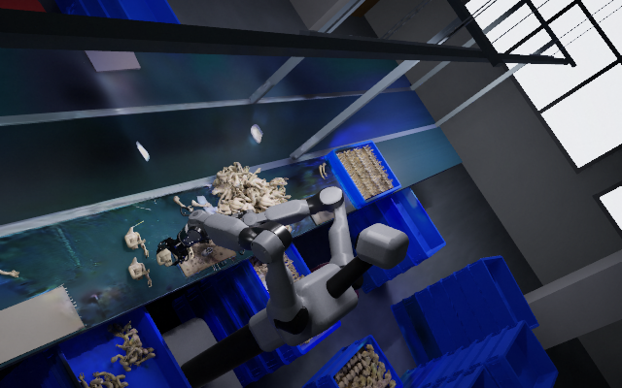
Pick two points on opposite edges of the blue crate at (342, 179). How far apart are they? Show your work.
Physical size ≈ 39.8 cm
Edge pixels: (346, 146), (379, 199)
Size in the image = √((379 − 346)² + (199 − 146)²) = 62 px
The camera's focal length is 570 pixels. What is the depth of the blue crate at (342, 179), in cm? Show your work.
Depth = focal length × physical size ÷ size in the image = 570 × 39.8 ÷ 62 = 365.9 cm
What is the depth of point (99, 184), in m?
2.25
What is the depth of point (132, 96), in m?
2.63
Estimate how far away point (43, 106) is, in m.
2.25
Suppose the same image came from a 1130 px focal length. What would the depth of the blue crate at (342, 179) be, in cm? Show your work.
Depth = focal length × physical size ÷ size in the image = 1130 × 39.8 ÷ 62 = 725.4 cm
